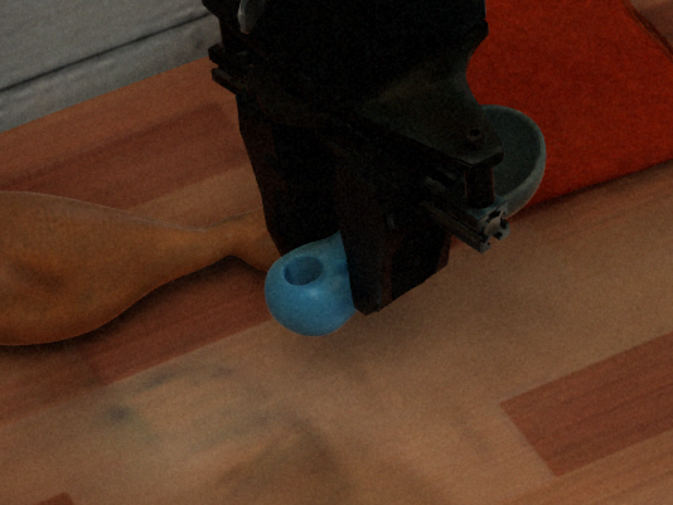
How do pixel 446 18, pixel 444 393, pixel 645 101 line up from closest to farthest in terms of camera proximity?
1. pixel 446 18
2. pixel 444 393
3. pixel 645 101

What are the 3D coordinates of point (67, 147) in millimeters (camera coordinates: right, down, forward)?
(-75, -29, 1066)

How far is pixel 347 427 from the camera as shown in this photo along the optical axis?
3.196ft

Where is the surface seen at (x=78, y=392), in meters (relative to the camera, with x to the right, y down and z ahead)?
(-0.067, 0.036, 0.993)

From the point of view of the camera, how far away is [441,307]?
100.4 cm

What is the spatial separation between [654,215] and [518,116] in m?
0.065

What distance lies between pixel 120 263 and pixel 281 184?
6.7 cm

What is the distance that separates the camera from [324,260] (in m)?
0.948

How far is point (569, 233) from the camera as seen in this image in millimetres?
1021

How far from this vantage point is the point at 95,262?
0.994m

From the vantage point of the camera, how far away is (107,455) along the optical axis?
0.974m

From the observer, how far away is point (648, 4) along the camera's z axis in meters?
1.090

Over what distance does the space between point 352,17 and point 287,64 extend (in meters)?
0.035

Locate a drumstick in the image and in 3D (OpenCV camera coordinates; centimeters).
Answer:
[23,268], at (-8.1, 0.4, 98.8)

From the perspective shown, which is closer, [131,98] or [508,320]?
[508,320]

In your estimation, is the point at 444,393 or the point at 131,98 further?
the point at 131,98

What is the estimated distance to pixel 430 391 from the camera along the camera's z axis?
98.1 cm

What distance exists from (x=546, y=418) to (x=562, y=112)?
0.364 feet
